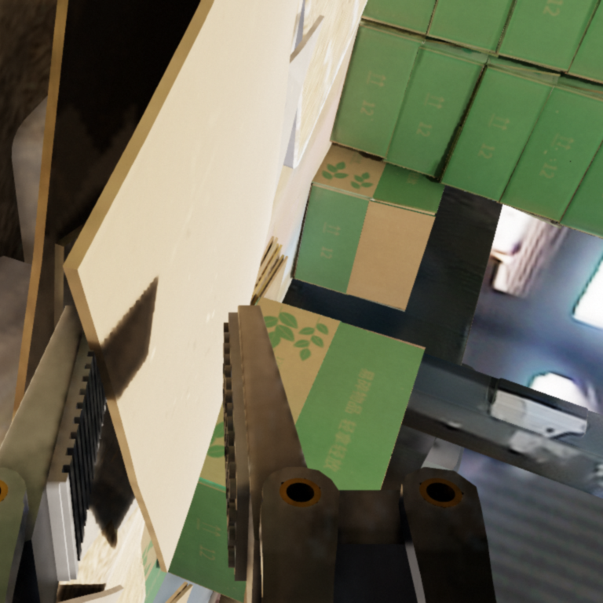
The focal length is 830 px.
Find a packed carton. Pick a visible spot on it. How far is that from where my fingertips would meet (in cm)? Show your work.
Where the fingertips would meet: at (163, 359), depth ≈ 17.9 cm
Packed carton: at (514, 91), depth ≈ 109.6 cm
Ahead = object depth - fingertip depth = 109.6 - 17.9 = 91.7 cm
Right of the fingertips ≈ 41.8 cm
Down from the fingertips ≈ -28.9 cm
Total distance = √(ahead² + right² + down²) = √(91.7² + 41.8² + (-28.9)²) = 104.8 cm
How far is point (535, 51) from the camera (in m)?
1.03
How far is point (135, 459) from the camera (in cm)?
22.2
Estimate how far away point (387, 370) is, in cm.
85.3
